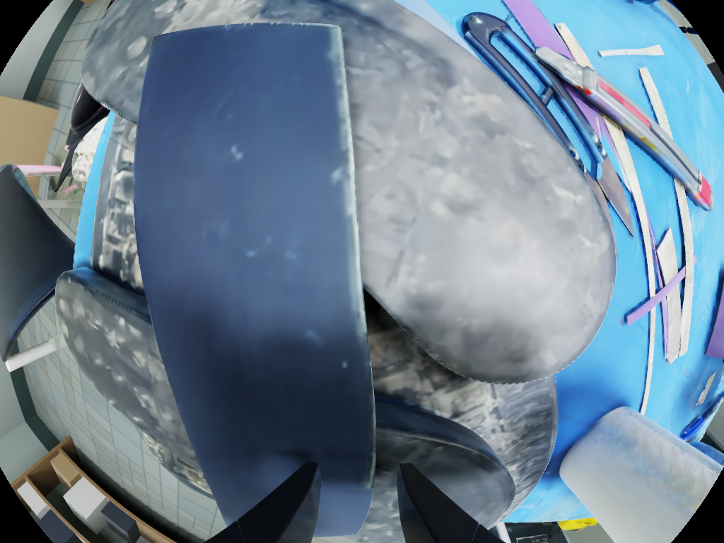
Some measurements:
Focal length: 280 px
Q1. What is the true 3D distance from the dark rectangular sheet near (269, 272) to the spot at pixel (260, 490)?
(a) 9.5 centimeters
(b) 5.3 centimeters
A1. a

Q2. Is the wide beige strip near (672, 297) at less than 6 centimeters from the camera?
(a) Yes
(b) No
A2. b

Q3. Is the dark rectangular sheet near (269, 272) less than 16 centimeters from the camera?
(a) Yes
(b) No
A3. a

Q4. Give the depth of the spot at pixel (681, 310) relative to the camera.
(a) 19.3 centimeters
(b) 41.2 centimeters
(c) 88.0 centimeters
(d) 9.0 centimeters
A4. d

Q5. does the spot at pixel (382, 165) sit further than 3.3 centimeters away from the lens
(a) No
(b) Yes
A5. b

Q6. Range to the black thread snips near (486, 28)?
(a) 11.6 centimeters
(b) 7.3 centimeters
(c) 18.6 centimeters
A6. b

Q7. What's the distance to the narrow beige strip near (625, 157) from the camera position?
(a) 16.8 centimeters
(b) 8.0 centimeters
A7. b

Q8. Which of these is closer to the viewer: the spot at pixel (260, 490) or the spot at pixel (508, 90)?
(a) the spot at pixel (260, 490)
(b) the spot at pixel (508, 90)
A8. b

